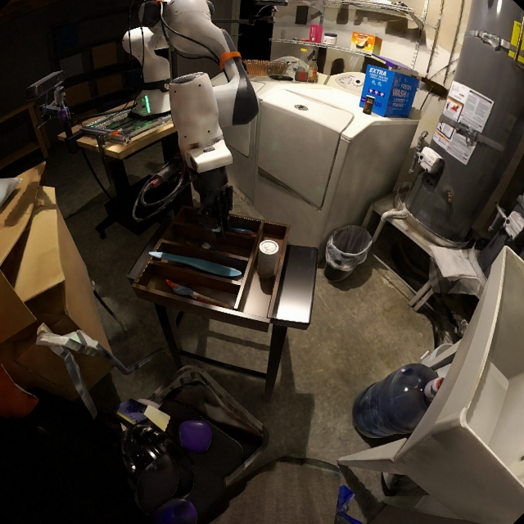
point-to-point distance the black wooden stool seen at (291, 307)–the large white appliance seen at (307, 135)	89.4 centimeters.
the trash bin end-to-end length	35.6 centimeters.
the trash bin distance from viewpoint	145.7 centimeters.
proximity winner the large white appliance seen at (307, 135) vs the black wooden stool seen at (291, 307)	The black wooden stool.
